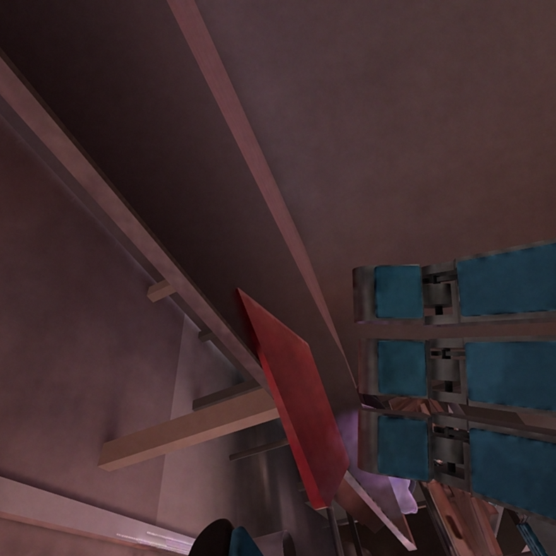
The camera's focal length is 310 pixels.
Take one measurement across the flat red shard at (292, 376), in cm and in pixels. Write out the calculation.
True size ~ 7.1 cm
Edges: (270, 313), (334, 494)
Apparent size = sqrt((334 - 270)**2 + (494 - 313)**2) = 192 px
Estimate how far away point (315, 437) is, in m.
0.117
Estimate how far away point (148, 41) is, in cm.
13.0
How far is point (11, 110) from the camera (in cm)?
111.2
